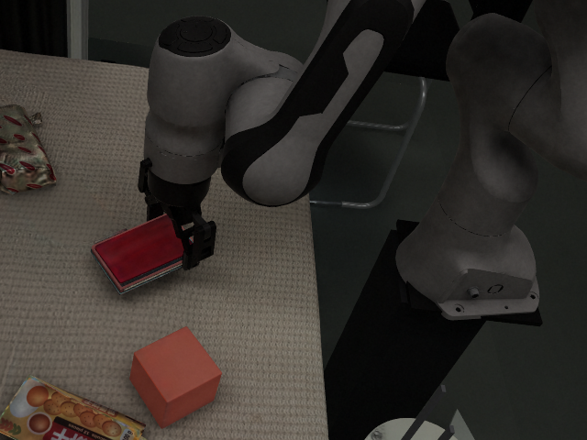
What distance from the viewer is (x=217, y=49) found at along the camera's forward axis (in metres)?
0.69

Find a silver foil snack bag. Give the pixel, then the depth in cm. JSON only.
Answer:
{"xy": [12, 166], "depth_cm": 98.3}

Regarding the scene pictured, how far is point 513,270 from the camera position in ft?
3.28

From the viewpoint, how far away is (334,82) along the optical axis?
0.63 metres

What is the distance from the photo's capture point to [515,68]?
0.80 m

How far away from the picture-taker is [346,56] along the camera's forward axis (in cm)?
61.5

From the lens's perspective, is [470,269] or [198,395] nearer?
[198,395]

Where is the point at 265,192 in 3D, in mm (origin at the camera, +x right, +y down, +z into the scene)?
(-27, -26, 694)

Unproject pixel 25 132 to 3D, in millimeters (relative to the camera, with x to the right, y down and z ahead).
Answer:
(-391, -128, 1036)

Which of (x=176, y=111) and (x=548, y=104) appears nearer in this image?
(x=176, y=111)

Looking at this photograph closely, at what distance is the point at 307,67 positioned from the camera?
0.63 meters

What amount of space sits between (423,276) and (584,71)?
15.32 inches

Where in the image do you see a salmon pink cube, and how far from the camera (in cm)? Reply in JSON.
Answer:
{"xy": [170, 368], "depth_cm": 79.3}

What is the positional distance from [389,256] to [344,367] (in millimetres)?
279

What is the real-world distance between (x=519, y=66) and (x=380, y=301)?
45.8 cm

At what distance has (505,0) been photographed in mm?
1770

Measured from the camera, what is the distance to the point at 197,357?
80.9 centimetres

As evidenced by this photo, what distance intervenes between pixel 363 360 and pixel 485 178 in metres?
0.42

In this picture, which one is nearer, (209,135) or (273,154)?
(273,154)
